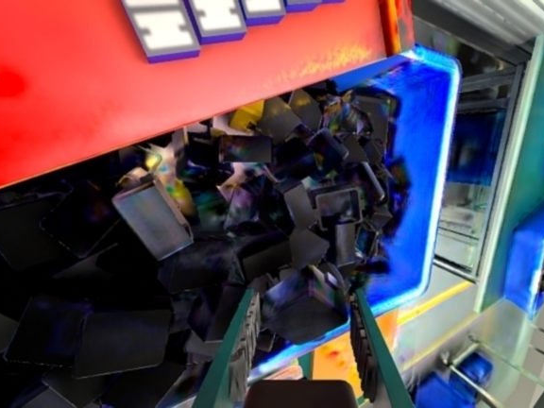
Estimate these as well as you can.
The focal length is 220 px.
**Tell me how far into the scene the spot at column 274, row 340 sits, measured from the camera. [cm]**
23.9 centimetres, roughly.

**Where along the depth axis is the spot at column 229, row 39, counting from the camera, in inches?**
It's about 4.2 inches away.

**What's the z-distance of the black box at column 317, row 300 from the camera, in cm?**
Maybe 11.3 centimetres.

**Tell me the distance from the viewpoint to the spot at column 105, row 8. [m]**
Depth: 0.095 metres.

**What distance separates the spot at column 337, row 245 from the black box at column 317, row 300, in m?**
Straight line: 0.082 metres.

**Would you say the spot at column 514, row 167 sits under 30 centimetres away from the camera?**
No.

